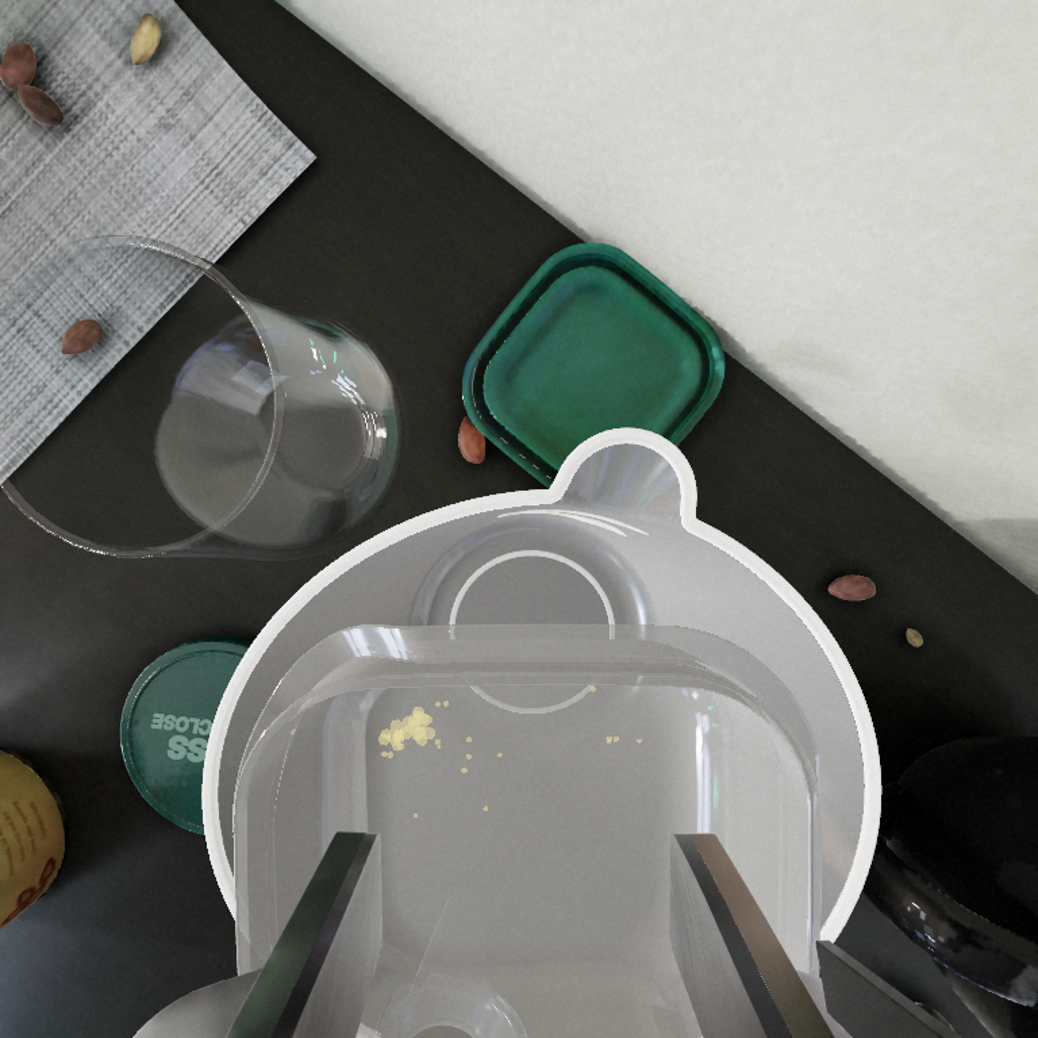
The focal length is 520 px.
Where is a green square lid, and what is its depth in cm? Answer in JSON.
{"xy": [545, 403], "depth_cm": 21.6}
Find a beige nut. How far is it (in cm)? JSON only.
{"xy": [150, 29], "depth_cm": 20.2}
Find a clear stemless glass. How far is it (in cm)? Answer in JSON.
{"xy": [281, 450], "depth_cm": 11.5}
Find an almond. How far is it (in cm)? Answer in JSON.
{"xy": [39, 104], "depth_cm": 20.3}
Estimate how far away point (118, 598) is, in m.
0.228
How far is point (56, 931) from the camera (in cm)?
24.1
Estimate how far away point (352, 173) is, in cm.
21.3
